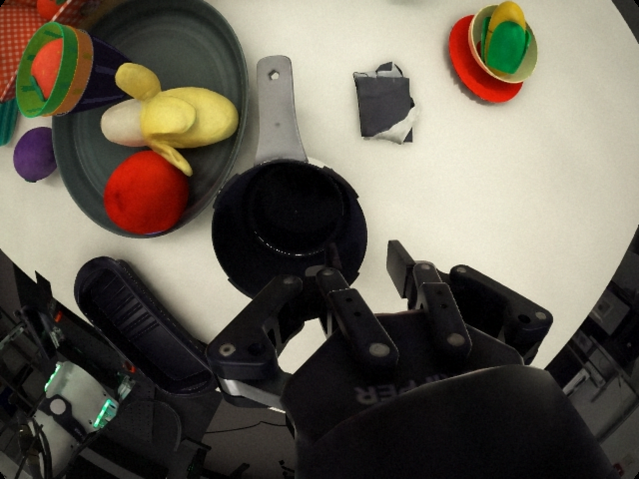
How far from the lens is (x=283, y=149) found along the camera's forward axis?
17.2 cm

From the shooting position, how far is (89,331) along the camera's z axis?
0.389 meters

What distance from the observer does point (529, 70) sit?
17.7cm

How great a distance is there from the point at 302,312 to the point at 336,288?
2.2cm

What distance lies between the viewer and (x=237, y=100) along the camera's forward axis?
216 mm

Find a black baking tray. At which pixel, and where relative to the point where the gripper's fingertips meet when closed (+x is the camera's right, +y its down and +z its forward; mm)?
(142, 341), offset (-300, 148, 164)

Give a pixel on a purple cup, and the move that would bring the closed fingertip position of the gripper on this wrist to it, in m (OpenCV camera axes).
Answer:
(106, 91), offset (-0.213, -0.139, -0.013)

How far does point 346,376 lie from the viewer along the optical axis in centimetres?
7.2

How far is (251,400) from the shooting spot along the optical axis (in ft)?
0.269

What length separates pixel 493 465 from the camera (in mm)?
23

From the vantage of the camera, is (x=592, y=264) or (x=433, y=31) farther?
(x=592, y=264)

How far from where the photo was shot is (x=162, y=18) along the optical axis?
6.97 inches

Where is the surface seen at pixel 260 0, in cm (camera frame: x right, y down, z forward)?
(-5.6, -22.7, 18.4)

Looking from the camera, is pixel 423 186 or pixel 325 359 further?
pixel 423 186

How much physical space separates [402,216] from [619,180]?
41.0 centimetres

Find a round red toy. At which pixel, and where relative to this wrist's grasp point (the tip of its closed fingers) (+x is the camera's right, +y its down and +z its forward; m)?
[147,209], offset (-0.164, -0.034, 0.012)

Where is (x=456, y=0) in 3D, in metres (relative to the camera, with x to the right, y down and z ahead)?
(0.141, -0.245, 0.177)

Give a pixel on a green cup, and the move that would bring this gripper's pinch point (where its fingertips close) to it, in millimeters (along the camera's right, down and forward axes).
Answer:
(63, 86), offset (-210, -120, -64)

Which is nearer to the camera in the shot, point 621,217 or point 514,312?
point 514,312

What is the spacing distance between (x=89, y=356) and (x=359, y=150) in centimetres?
67.3

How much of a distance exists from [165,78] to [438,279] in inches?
11.28
